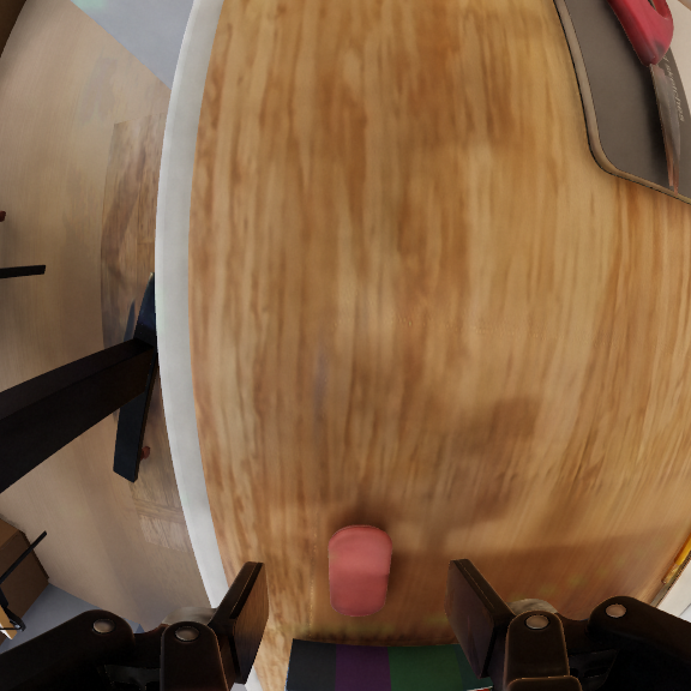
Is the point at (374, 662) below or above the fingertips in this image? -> The point at (374, 662) appears below the fingertips in the image.
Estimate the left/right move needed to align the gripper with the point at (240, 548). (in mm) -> Best guess: 44 millimetres to the left.
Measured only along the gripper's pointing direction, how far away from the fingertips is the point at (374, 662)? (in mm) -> The point at (374, 662) is 32 millimetres ahead.
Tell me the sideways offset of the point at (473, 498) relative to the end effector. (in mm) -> That's 41 millimetres to the right.
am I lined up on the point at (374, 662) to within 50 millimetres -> No
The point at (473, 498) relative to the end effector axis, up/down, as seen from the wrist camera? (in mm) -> Jog 27 millimetres up.
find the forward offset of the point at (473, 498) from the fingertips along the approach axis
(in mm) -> 8 millimetres ahead.
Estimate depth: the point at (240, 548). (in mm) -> It's roughly 112 millimetres from the lens.
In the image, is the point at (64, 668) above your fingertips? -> No.
